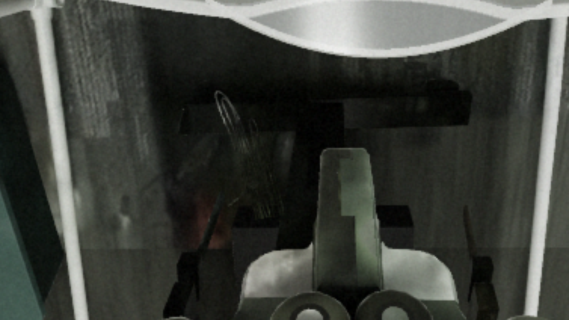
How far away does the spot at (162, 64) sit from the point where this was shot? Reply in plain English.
The camera is 115.1 cm from the spot at (162, 64).

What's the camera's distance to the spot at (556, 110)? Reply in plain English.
Maybe 107.3 cm.

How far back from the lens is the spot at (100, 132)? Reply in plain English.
It's roughly 124.3 cm from the lens.

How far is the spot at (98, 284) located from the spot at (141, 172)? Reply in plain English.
Around 37.5 cm, point to point.

